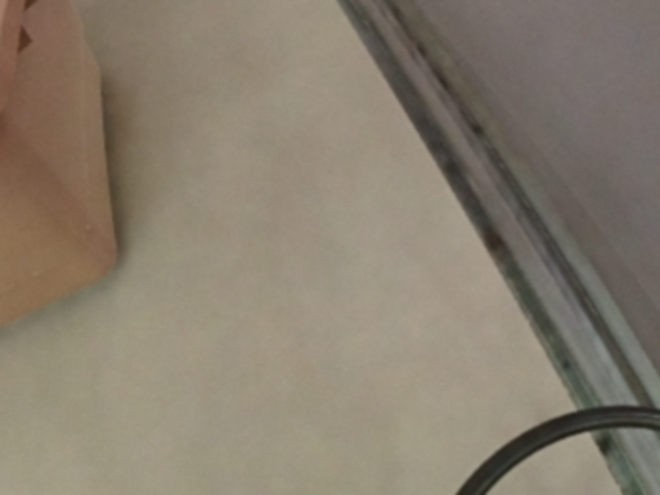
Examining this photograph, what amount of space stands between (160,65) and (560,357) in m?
0.300

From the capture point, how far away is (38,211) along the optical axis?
0.215m

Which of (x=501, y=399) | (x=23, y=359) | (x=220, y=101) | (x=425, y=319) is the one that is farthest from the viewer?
(x=220, y=101)

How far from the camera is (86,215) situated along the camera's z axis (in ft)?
0.817

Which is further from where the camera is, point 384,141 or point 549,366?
point 384,141

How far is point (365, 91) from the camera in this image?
31.7cm

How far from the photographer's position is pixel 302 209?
28.8 cm

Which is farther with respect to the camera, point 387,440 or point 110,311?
point 110,311

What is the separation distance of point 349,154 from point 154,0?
0.220 m

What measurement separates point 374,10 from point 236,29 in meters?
0.111

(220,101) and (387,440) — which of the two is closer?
(387,440)

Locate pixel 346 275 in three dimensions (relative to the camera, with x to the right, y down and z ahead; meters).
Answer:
(0.008, 0.013, 0.268)

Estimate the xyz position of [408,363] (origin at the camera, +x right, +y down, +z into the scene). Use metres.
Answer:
(0.034, 0.051, 0.245)

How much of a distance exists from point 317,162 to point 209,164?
0.061 meters

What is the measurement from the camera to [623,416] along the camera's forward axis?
0.106 m

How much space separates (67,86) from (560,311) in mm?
283

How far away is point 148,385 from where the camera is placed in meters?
0.260

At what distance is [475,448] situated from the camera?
8.80 inches

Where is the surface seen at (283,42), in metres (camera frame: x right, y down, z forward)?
(-0.032, -0.129, 0.346)

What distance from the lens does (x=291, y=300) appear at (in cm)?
26.7

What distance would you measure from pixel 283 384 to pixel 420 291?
75 mm

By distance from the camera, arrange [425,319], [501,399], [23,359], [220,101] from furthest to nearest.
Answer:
1. [220,101]
2. [23,359]
3. [425,319]
4. [501,399]

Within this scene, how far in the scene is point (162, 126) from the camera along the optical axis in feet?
1.085
